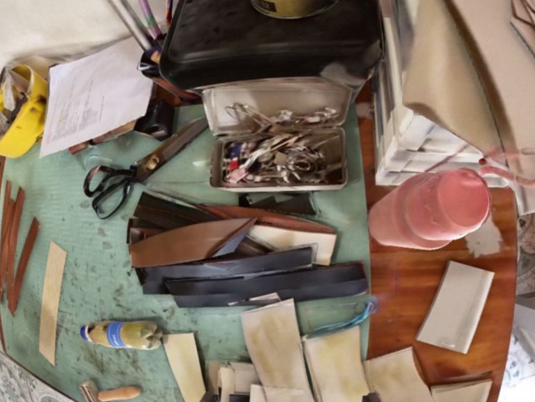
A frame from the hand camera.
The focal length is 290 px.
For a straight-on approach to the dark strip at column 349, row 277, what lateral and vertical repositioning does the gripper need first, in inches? Move 3 in right and 1 in up.
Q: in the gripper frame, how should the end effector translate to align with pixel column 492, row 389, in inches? Slide 13 in right and 8 in down.
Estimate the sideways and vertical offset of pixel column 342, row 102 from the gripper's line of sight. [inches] Roughly 2 in right and 9 in up.
